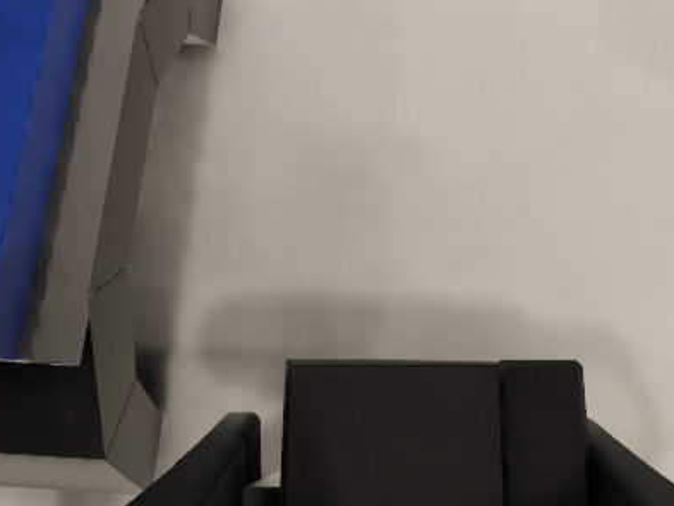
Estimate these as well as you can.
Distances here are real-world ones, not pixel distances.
For the log: distance between pixel [282, 112] and pixel [129, 9]?
About 3 inches, straight-line.
From where this photo was taken, how far away is pixel [254, 253]?
Looks like 8 inches.
How much farther off is pixel [554, 69] than pixel [2, 69]?
That's about 4 inches.
Work out how far pixel [554, 69] is from pixel [254, 253].
~4 inches
Who is nearer to the camera, pixel [467, 201] or pixel [129, 9]?
Pixel [129, 9] sits closer.
How far away from the viewer does pixel [475, 354] sit?
It's about 8 inches away.
